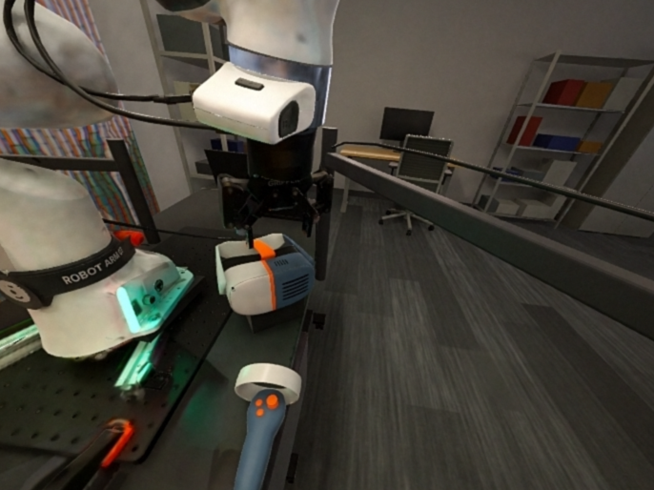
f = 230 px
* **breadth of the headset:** 0.168 meters.
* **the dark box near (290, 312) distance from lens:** 0.475 meters.
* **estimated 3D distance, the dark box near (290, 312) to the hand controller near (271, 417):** 0.198 meters.
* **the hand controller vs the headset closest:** The hand controller.
